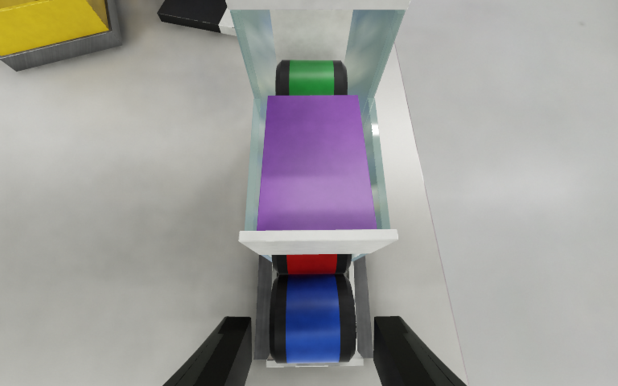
How wide is the blue cylinder at (319, 335), for grasping purposes (centimeters)? 3.5
